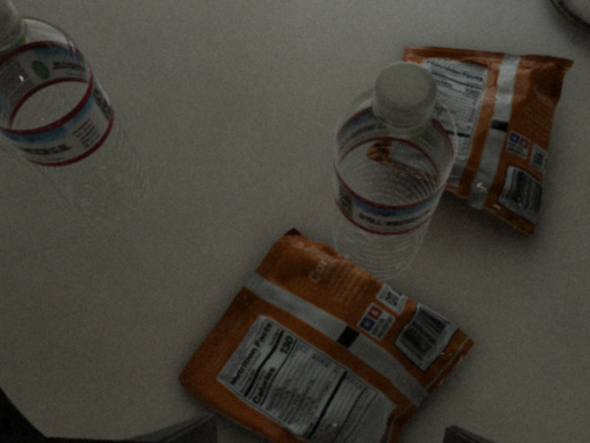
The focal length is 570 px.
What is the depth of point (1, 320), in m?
0.417
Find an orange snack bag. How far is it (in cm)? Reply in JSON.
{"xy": [359, 372], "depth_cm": 36.4}
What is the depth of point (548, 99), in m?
0.449
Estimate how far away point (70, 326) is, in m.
0.415
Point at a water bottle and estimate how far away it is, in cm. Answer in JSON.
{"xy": [58, 114], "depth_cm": 31.4}
